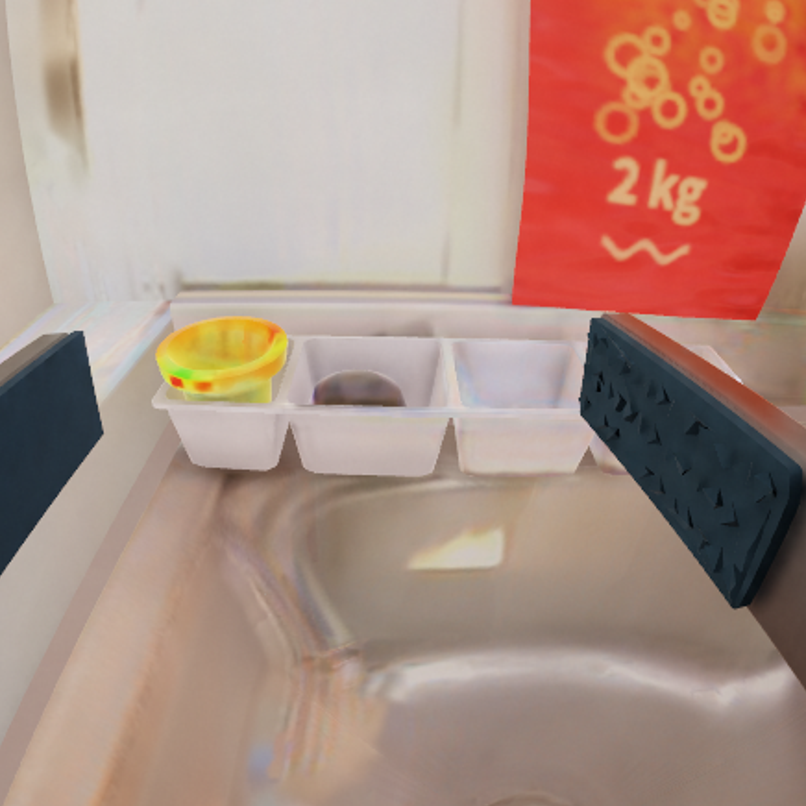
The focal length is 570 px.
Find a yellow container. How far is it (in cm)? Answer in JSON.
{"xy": [233, 350], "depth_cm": 29.3}
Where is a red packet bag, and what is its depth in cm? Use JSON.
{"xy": [651, 47], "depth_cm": 20.2}
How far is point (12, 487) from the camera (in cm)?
6.6
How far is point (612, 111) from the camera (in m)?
0.227
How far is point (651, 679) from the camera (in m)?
0.306
